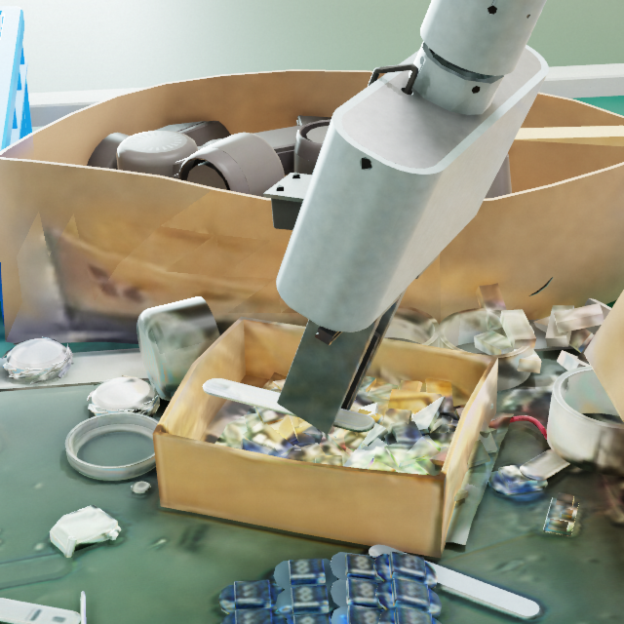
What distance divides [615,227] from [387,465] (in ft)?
0.92

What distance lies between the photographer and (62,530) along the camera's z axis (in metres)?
0.72

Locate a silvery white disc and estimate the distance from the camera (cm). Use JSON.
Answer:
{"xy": [48, 366], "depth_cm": 86.7}

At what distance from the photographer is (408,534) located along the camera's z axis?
28.03 inches

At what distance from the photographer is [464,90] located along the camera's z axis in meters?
0.55

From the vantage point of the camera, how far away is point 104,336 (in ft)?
3.14

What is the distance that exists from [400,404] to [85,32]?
0.91m

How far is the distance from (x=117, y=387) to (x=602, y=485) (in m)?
0.30

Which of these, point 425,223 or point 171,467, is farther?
point 171,467

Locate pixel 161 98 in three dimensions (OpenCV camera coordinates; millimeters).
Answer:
(-114, -162, 1036)

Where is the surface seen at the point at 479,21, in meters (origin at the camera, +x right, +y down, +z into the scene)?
(0.065, -0.112, 0.528)

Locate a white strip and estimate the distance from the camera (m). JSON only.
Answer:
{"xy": [227, 393], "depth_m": 0.695}

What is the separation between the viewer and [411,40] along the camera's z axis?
5.017 feet

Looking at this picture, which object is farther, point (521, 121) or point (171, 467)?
point (171, 467)

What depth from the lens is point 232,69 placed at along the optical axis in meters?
1.44

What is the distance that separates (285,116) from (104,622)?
0.52 meters

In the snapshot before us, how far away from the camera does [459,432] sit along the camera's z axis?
72.7cm

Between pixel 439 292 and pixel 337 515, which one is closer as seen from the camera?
pixel 337 515

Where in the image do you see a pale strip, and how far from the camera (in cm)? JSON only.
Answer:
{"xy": [480, 592], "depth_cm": 68.5}

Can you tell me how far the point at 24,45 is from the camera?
1523 mm
